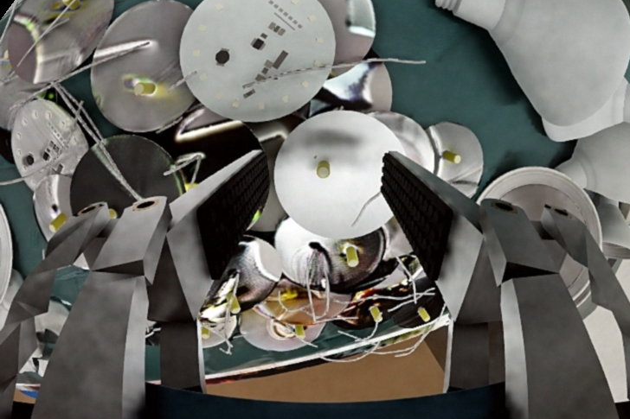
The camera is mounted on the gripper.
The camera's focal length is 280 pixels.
- If the end effector travels 90 mm straight along where it's pointed, does it stop short of point (x=281, y=334)?
[A] No [B] Yes
- [A]
- If the end effector travels 30 mm straight along where it's pointed, does it stop short of point (x=510, y=183)?
[A] No [B] Yes
- [B]
- If the end effector travels 60 mm straight along where it's pointed, does it stop short of point (x=258, y=226)?
[A] Yes [B] No
- [B]
- Would the gripper have to move left or right to meet point (x=281, y=334)?
[A] right [B] left
- [B]
- How far do the fingertips need to slide left or right to match up with point (x=258, y=226)?
[A] left 44 mm [B] right 44 mm
- [A]
